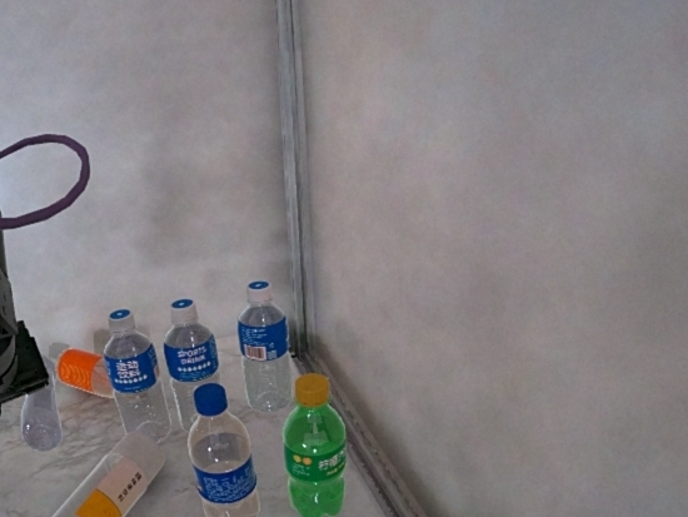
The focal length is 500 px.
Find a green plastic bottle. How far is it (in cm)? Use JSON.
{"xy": [304, 443], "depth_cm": 42.2}
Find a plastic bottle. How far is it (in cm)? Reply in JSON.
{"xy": [238, 503], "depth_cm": 43.5}
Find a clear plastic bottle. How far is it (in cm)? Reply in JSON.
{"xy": [79, 512], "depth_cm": 41.6}
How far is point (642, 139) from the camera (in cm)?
19.9
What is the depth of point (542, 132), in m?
0.270
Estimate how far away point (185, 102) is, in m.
0.674
